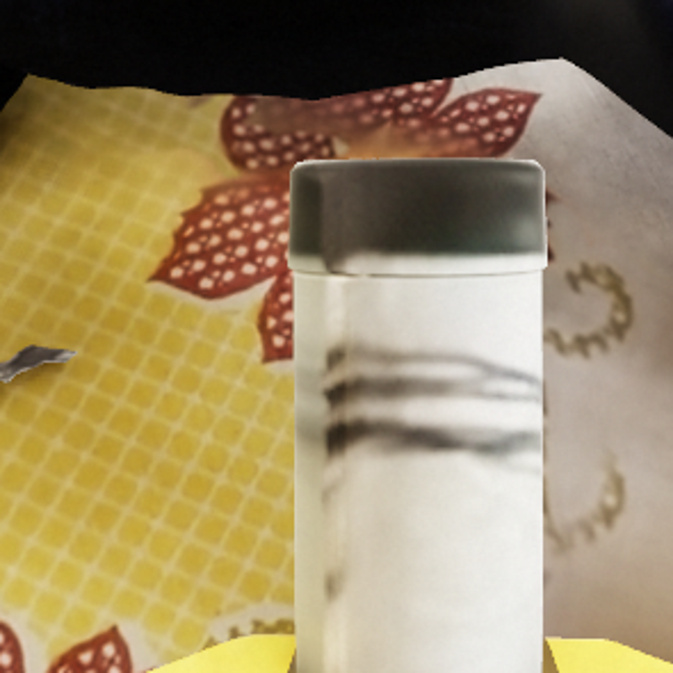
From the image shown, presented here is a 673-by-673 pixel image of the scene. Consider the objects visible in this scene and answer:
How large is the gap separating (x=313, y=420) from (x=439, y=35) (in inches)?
4.44

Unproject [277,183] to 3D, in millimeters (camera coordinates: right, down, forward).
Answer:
(-10, -27, 206)

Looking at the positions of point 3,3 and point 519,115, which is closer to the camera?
point 3,3

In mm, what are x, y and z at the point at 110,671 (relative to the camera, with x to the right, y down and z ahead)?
(-33, 50, 181)

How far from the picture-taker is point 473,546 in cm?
7.9

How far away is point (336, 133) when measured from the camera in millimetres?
209

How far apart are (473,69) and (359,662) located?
0.12m

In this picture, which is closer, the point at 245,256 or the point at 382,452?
the point at 382,452

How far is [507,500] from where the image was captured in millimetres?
81

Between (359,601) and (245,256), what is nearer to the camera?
(359,601)

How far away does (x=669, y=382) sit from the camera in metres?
0.19

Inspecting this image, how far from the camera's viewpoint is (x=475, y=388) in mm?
78

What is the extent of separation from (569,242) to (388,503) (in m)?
0.13

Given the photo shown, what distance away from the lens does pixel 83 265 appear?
202 mm

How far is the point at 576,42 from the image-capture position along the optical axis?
17.1cm

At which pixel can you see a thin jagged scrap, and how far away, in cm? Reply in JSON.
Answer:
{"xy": [37, 357], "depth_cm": 19.4}

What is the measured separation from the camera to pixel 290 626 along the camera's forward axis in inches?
7.16
